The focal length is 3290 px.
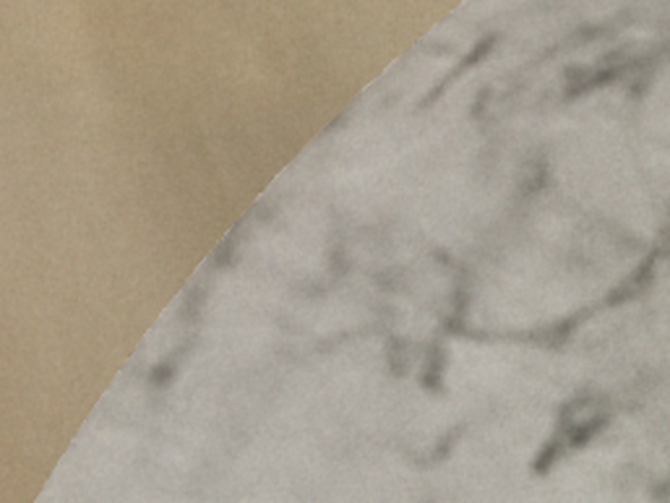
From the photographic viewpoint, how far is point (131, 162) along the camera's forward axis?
191.6 centimetres

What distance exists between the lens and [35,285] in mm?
1898

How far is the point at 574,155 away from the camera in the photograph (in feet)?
3.309

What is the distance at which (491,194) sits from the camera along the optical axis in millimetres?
1010

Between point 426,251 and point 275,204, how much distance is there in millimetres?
53

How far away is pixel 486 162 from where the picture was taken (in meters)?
1.015

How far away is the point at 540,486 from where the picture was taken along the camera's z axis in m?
0.967

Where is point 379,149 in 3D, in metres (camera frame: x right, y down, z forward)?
(0.014, -0.032, 1.026)

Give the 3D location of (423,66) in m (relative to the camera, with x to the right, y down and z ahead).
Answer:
(0.028, -0.058, 1.034)

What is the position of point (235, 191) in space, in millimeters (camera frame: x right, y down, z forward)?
(-57, -34, 1891)

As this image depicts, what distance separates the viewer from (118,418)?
1009 millimetres

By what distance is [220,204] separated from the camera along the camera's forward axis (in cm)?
189.0

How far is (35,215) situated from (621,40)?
0.935 meters

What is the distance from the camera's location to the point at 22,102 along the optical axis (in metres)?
1.951
